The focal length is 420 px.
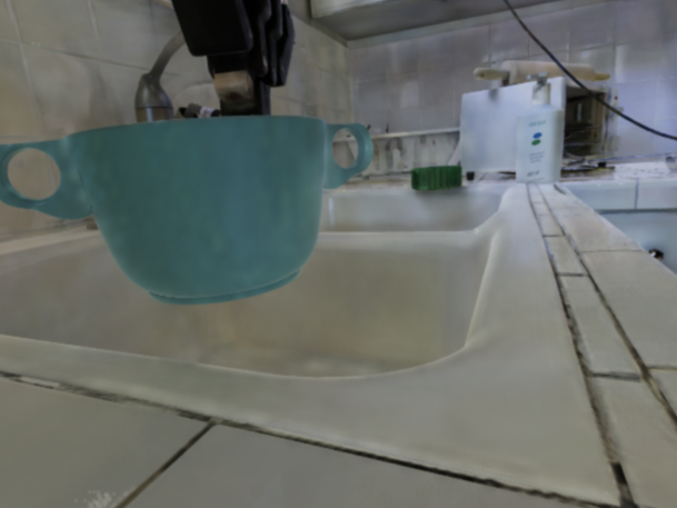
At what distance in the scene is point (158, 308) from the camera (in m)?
0.542

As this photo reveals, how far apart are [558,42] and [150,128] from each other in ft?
4.812

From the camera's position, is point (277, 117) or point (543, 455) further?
point (277, 117)

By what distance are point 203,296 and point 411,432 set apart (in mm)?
87

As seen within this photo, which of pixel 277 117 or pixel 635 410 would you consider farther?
pixel 277 117

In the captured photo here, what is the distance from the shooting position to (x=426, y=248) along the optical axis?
0.483 m

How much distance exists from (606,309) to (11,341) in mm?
257

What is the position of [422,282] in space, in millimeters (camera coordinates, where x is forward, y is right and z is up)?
(490, 98, -34)

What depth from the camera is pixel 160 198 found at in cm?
13.0

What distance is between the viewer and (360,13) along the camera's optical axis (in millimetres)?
1216

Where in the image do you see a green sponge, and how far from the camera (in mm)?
(425, 179), 826 mm

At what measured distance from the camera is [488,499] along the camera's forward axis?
84 millimetres

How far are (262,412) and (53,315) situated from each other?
40.4cm

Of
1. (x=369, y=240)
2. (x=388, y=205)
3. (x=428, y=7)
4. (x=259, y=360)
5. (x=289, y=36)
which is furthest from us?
(x=428, y=7)

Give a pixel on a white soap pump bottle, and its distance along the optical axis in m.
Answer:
(545, 143), 0.774 m

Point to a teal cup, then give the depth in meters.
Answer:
(176, 196), 0.130 meters

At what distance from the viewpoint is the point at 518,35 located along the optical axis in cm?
129.1

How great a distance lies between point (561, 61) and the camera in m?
1.266

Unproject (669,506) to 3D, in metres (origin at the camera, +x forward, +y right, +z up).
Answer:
(0.080, 0.062, -0.047)

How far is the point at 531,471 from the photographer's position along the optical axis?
0.089 meters
